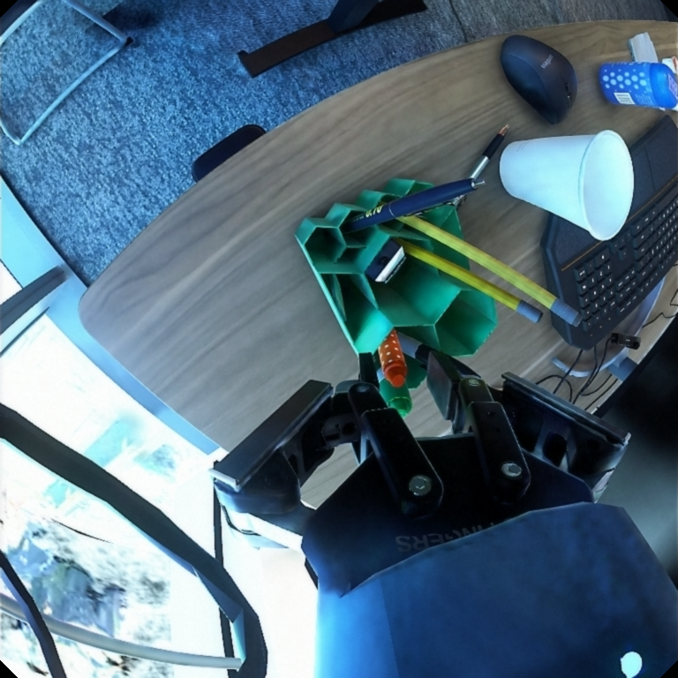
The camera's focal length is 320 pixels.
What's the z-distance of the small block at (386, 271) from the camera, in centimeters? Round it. From where the picture was taken, the small block at (386, 271) is about 19 cm away.
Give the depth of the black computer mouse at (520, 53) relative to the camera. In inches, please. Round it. The camera sees the black computer mouse at (520, 53) at a depth of 7 in.
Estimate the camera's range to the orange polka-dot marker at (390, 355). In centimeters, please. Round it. The distance from the camera to the orange polka-dot marker at (390, 355) is 19 cm.
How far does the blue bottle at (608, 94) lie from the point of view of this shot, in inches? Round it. The camera sees the blue bottle at (608, 94) at a depth of 8 in.
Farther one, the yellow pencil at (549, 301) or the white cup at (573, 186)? Of the yellow pencil at (549, 301) and the white cup at (573, 186), the one with the larger depth is the white cup.
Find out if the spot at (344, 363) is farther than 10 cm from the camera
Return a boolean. True
